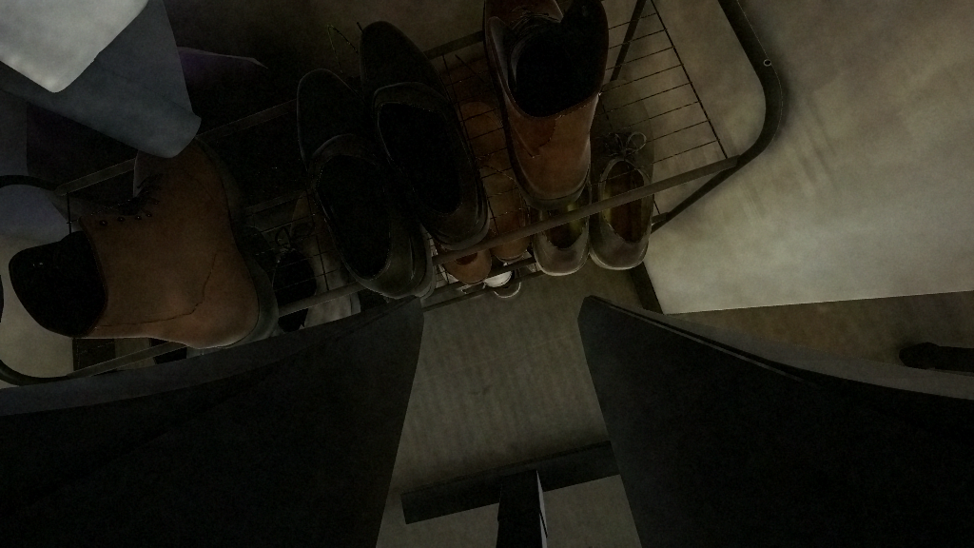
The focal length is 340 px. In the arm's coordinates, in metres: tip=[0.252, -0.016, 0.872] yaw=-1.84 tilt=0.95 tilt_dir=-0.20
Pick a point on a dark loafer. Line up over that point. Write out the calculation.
Dark loafer: pixel (421, 116)
Going straight down, the gripper lands at: (520, 325)
Gap right in the image: about -0.113 m
Gap up in the image: about 0.251 m
Image right, in the arm's axes = (cos(yaw), sin(yaw)) = (cos(-1.84), sin(-1.84)) = (-0.266, -0.964)
Image up, in the arm's axes = (-sin(yaw), cos(yaw)) = (0.964, -0.266)
Move = gap right * image right + gap up * image up = -0.113 * (-0.266, -0.964) + 0.251 * (0.964, -0.266) = (0.272, 0.042) m
New position = tip + move = (0.252, -0.016) + (0.272, 0.042) = (0.524, 0.026) m
Length of the move = sqrt(0.272^2 + 0.042^2) = 0.275 m
Lined up before moving (within 0.02 m)? 0.275 >= 0.02, so no
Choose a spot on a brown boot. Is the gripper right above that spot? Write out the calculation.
Brown boot: pixel (556, 76)
Going straight down, the gripper lands at: (520, 325)
Gap right in the image: about 0.050 m
Gap up in the image: about 0.280 m
Image right, in the arm's axes = (cos(yaw), sin(yaw)) = (cos(-1.84), sin(-1.84)) = (-0.266, -0.964)
Image up, in the arm's axes = (-sin(yaw), cos(yaw)) = (0.964, -0.266)
Move = gap right * image right + gap up * image up = 0.050 * (-0.266, -0.964) + 0.280 * (0.964, -0.266) = (0.257, -0.123) m
New position = tip + move = (0.252, -0.016) + (0.257, -0.123) = (0.509, -0.139) m
Length of the move = sqrt(0.257^2 + (-0.123)^2) = 0.285 m
Lined up (within 0.02 m)? 0.285 >= 0.02, so no
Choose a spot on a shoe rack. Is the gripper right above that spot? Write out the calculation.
Shoe rack: pixel (775, 109)
Going straight down, the gripper lands at: (520, 325)
Gap right in the image: about 0.256 m
Gap up in the image: about 0.203 m
Image right, in the arm's axes = (cos(yaw), sin(yaw)) = (cos(-1.84), sin(-1.84)) = (-0.266, -0.964)
Image up, in the arm's axes = (-sin(yaw), cos(yaw)) = (0.964, -0.266)
Move = gap right * image right + gap up * image up = 0.256 * (-0.266, -0.964) + 0.203 * (0.964, -0.266) = (0.128, -0.301) m
New position = tip + move = (0.252, -0.016) + (0.128, -0.301) = (0.380, -0.317) m
Length of the move = sqrt(0.128^2 + (-0.301)^2) = 0.327 m
Lined up (within 0.02 m)? 0.327 >= 0.02, so no
